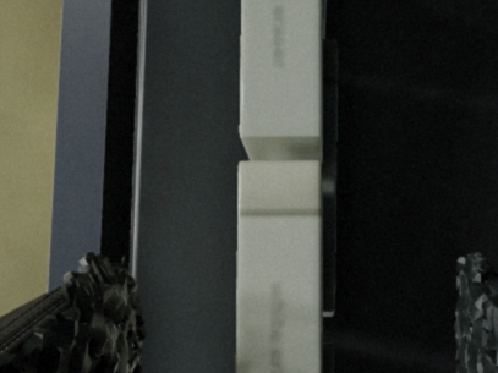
Question: Give the along-axis distance from the fingertip plane to the spot at (296, 180). I need it in millimeters. Number only.
Answer: 6

Question: Measured only along the gripper's pointing direction, how far away from the fingertips is the spot at (96, 26), in millimeters? Number only.
Answer: 65

Question: Please report the distance between the lens and the spot at (344, 160). I need it in millimeters. Number only.
Answer: 141

Question: Using the camera on the wrist, should the hand be nudged up or down to point right at the spot at (96, 26)?
Answer: up

Question: Sideways and up-down adjustment to point the claw at the spot at (344, 160), in millimeters? Number only. Positive means left and down.
Answer: [-8, -1]

Question: For the next grasp on the spot at (96, 26), shift left or shift right?
Answer: left

